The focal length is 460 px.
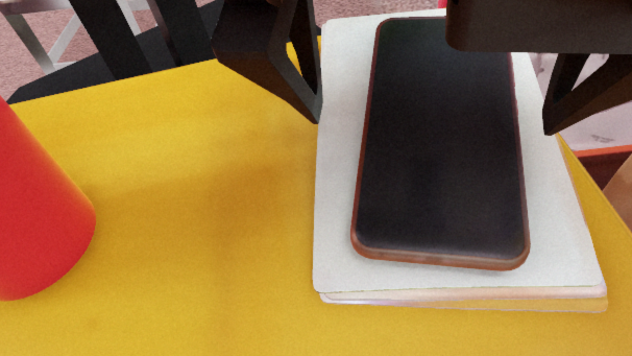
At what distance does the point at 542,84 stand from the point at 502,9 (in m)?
0.793

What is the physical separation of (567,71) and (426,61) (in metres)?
0.096

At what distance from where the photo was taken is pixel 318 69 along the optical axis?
211 mm

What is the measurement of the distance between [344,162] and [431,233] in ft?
0.206

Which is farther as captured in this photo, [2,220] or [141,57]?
[141,57]

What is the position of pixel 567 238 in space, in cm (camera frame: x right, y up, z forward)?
(11.2, -2.7, 20.8)

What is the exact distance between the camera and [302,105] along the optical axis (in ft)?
0.633

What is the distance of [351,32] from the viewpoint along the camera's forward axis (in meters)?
0.311

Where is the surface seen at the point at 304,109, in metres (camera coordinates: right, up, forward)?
(-0.005, 0.029, 0.197)

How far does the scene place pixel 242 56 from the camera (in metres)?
0.149

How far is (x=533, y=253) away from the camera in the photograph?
0.207 meters

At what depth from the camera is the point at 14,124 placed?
20.5 cm

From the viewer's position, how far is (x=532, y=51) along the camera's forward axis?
0.129 metres

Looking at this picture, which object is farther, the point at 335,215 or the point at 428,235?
the point at 335,215

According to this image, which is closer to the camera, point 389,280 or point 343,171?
point 389,280

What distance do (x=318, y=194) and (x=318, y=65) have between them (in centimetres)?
6.5

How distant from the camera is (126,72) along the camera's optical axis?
642mm
